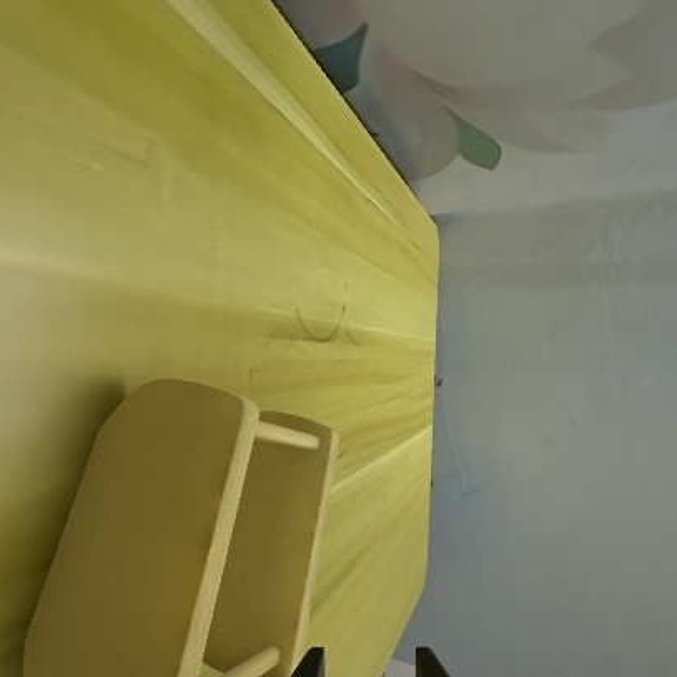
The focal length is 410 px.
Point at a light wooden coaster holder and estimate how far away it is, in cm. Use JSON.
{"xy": [247, 506], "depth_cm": 19.7}
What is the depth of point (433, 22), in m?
0.269
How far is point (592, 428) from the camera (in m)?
0.623
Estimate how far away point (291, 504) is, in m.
0.189
